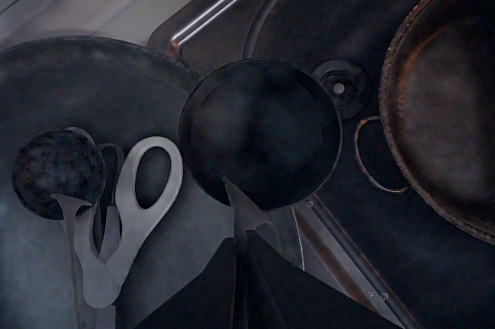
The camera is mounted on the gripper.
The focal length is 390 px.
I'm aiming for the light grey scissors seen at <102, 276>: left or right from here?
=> Left.
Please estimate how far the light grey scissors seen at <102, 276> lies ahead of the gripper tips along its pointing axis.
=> 11.9 cm.
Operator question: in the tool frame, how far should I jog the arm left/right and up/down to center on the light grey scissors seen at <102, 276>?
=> Left: 8.9 cm, down: 11.0 cm.
